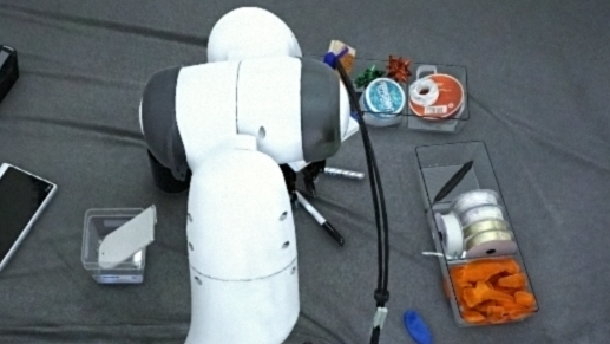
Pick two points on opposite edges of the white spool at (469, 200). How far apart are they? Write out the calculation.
Real span ≈ 8.1 cm
Endpoints: (449, 206), (496, 193)
Span in pixels = √((496 − 449)² + (206 − 193)²) = 49 px
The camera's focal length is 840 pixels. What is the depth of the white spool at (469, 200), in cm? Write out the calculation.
Distance = focal length × real span ÷ span in pixels = 840 × 8.1 ÷ 49 = 138.9 cm
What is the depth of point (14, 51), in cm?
164.7
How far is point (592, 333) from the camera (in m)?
1.370
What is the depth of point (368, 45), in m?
1.714
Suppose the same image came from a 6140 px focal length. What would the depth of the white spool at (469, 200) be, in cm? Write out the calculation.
Distance = focal length × real span ÷ span in pixels = 6140 × 8.1 ÷ 49 = 1015.0 cm
